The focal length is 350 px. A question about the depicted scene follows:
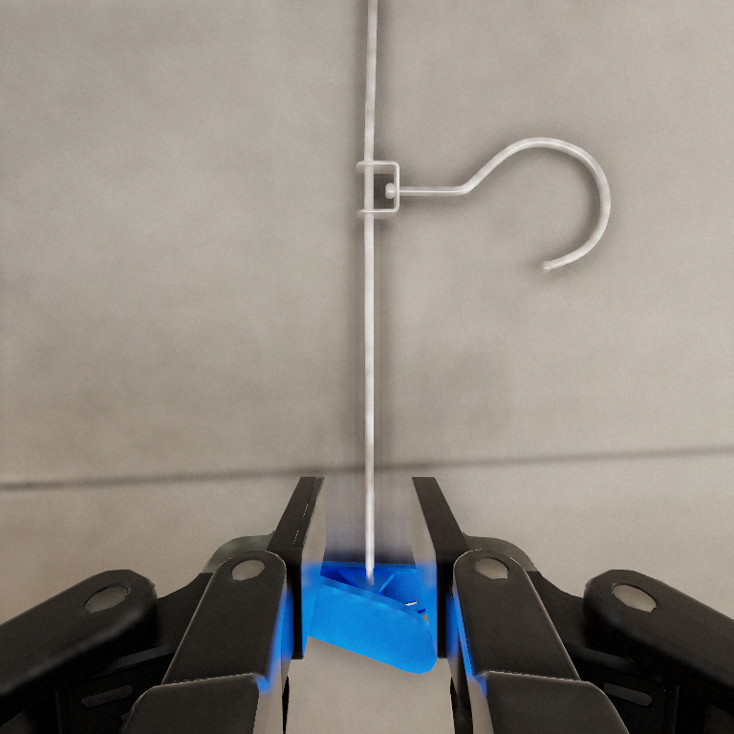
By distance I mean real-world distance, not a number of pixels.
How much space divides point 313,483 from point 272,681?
0.174 feet

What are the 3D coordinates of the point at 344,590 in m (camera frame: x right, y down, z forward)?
(-0.007, 0.073, 0.112)

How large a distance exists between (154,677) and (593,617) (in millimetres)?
61

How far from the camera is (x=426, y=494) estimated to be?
8.7cm

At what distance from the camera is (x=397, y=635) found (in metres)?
0.105

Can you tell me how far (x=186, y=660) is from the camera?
0.130 ft

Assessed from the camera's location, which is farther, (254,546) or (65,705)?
(254,546)

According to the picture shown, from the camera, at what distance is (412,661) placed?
10.3 centimetres

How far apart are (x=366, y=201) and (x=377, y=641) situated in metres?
0.138

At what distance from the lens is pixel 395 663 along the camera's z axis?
0.347 ft

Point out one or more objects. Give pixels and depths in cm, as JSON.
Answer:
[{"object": "curved hook", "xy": [548, 141], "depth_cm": 11.1}, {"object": "blue clip", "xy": [383, 621], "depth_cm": 10.7}]

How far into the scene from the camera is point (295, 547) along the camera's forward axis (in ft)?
0.214

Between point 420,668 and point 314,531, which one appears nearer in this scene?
point 314,531

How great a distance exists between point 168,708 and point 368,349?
0.298 feet

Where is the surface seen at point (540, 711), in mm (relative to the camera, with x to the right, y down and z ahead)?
(15, 31, 31)

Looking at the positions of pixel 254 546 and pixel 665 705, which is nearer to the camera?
pixel 665 705

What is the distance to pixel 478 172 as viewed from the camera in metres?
0.111

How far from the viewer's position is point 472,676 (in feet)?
0.128
